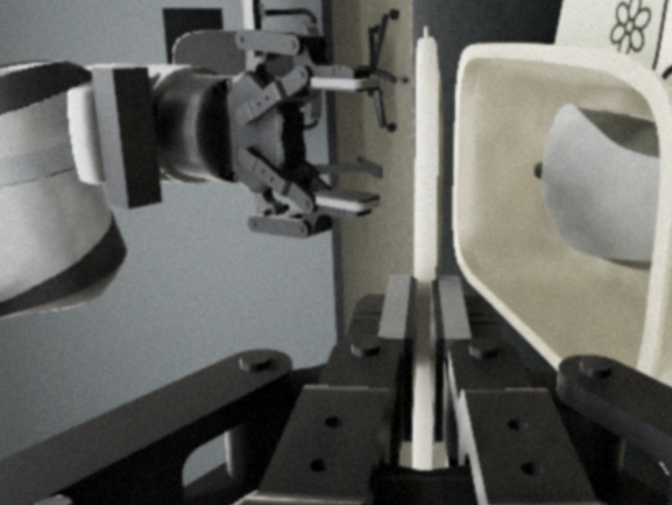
Q: Is the surface at (625, 418) further away from the camera than the surface at (194, 487)?
(a) Yes (b) No
A: b
Q: Is it the surface at (53, 99) or the surface at (561, 277) that's closer to the camera?
(a) the surface at (561, 277) (b) the surface at (53, 99)
A: a
Q: Tell me: the surface at (671, 492) or the surface at (408, 418), which is nearer the camera?
(a) the surface at (408, 418) (b) the surface at (671, 492)
A: b
Q: What's the depth to the surface at (418, 160)?
(a) 0.15 meters (b) 0.21 meters
A: a
